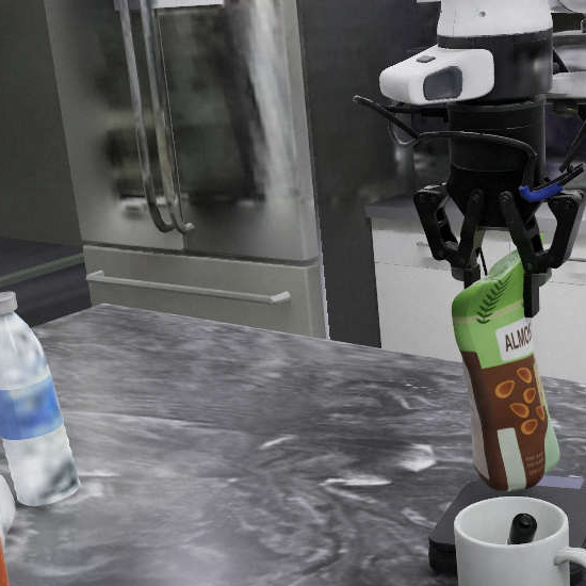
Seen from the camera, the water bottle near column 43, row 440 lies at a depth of 121 centimetres.
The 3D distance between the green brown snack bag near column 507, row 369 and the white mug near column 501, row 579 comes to 19 centimetres.
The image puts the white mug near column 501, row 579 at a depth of 85 centimetres.
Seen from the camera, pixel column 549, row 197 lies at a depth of 95 centimetres.
